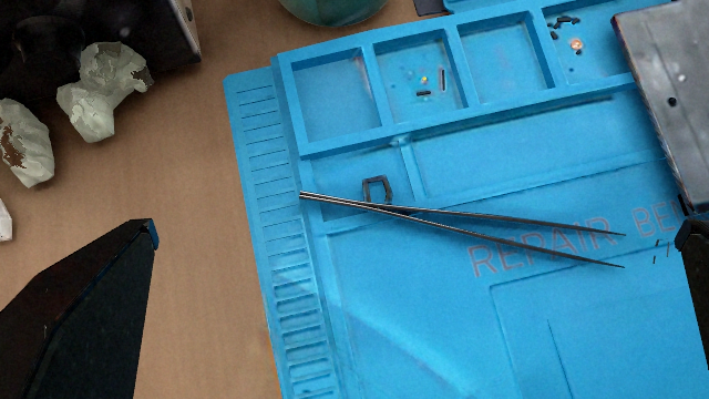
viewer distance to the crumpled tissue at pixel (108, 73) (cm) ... 24.3
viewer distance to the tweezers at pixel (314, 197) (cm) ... 24.4
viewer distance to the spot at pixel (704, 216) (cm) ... 25.2
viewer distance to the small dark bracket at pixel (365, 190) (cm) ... 25.4
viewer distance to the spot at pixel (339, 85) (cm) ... 27.1
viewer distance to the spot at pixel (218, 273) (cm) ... 24.9
